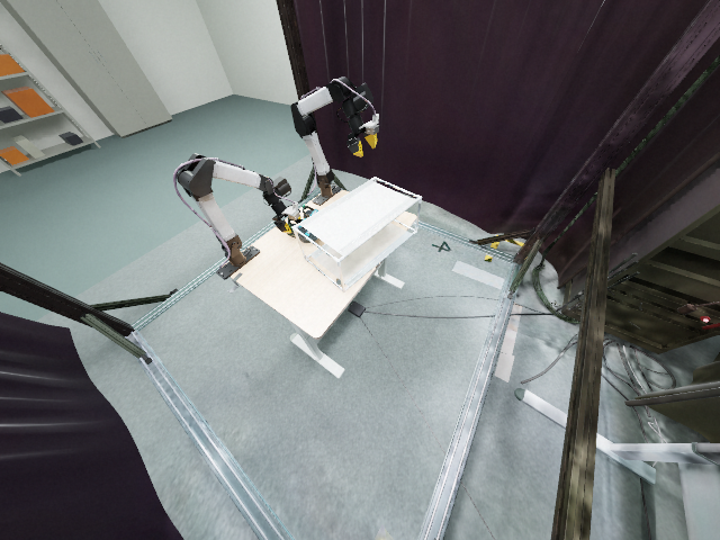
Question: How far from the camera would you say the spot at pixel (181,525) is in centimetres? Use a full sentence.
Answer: In camera coordinates, the spot at pixel (181,525) has a depth of 95.0 cm.

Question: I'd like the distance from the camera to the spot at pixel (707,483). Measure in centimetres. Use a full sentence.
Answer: The photo places the spot at pixel (707,483) at a depth of 73.1 cm.

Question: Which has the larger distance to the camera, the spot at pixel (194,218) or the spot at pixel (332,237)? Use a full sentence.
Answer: In terms of distance to the camera, between the spot at pixel (194,218) and the spot at pixel (332,237) the larger belongs to the spot at pixel (194,218).

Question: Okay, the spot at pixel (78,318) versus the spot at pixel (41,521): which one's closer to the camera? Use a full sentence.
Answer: Between the spot at pixel (78,318) and the spot at pixel (41,521), the lens is nearest to the spot at pixel (41,521).

